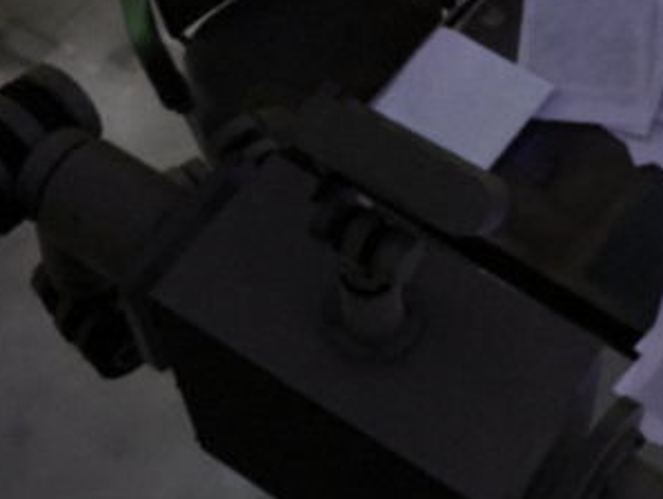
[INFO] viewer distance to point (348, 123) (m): 0.97
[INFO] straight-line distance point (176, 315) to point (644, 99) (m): 1.25
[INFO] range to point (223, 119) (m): 2.54
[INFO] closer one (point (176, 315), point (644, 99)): point (176, 315)
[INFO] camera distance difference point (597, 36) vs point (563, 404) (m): 1.19
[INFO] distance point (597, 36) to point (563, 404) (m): 1.30
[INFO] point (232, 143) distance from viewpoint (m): 1.67
